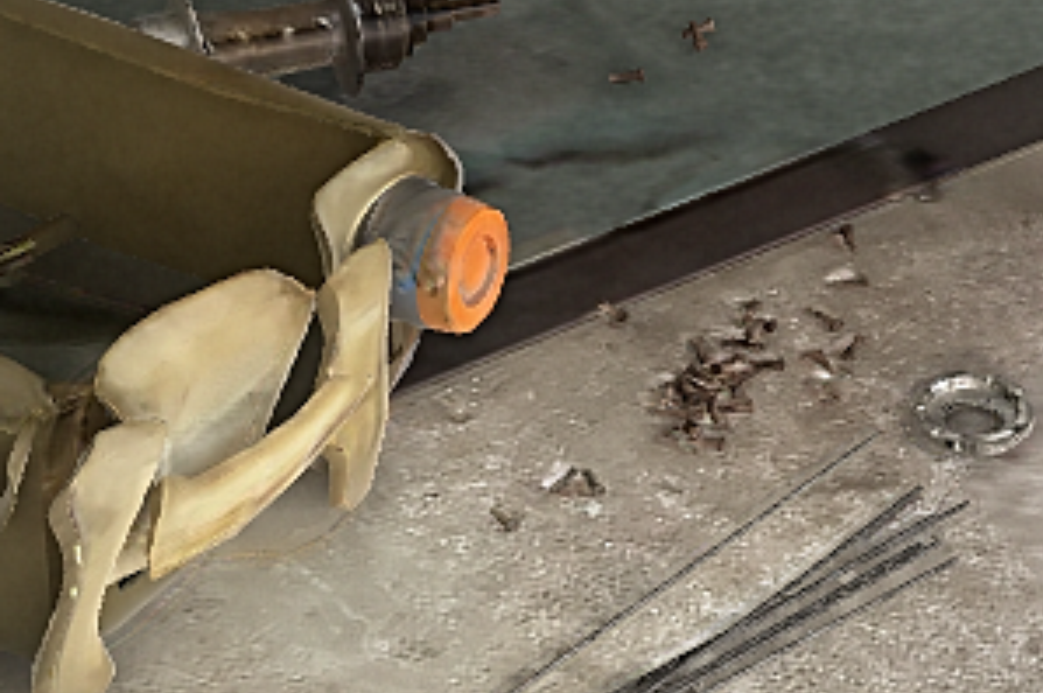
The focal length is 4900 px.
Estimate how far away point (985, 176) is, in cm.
169.2
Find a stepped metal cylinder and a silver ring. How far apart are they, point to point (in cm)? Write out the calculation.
Stepped metal cylinder: pixel (320, 29), depth ≈ 169.3 cm
Silver ring: pixel (1013, 411), depth ≈ 158.3 cm
Gap across the image ≈ 27.3 cm
Depth gap = 169.3 - 158.3 = 11.0 cm
Straight-line distance = √(gap across the image² + depth gap²) = √(27.3² + 11.0²) = 29.4 cm
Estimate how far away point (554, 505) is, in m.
1.54
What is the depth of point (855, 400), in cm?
158.7
